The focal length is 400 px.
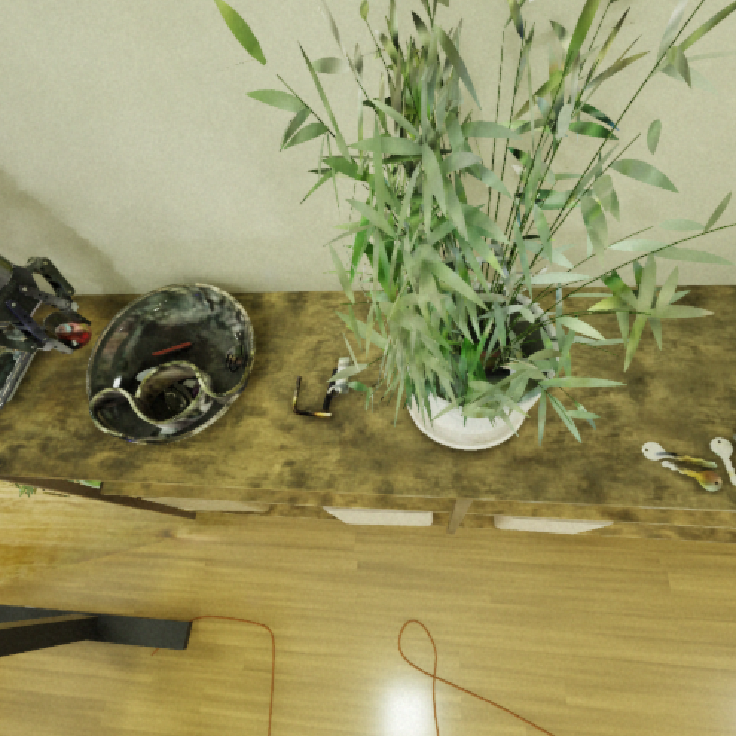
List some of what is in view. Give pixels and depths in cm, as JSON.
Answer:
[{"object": "dark dish", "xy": [197, 320], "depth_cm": 71.9}, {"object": "potted plant", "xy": [436, 348], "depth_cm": 24.3}]

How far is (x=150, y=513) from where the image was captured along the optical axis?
1.370m

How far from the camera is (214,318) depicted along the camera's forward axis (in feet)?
2.333

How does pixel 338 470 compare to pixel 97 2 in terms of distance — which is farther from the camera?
pixel 338 470

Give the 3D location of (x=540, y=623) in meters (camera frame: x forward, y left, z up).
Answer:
(1.023, -0.490, -0.726)

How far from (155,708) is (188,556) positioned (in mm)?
407

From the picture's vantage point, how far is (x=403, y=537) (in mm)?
1194

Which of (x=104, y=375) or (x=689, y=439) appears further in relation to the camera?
(x=104, y=375)

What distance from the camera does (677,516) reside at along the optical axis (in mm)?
740

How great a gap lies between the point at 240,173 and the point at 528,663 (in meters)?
1.292

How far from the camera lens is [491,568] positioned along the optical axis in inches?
43.71

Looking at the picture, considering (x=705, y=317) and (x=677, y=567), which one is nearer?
(x=705, y=317)

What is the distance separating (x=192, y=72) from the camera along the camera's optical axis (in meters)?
0.441

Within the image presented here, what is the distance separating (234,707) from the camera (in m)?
1.055

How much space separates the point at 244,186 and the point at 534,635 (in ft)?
4.112

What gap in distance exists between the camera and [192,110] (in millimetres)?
475

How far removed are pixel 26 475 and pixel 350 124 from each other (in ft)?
2.299

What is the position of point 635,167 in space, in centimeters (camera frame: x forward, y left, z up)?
(19.2, -12.9, 9.4)
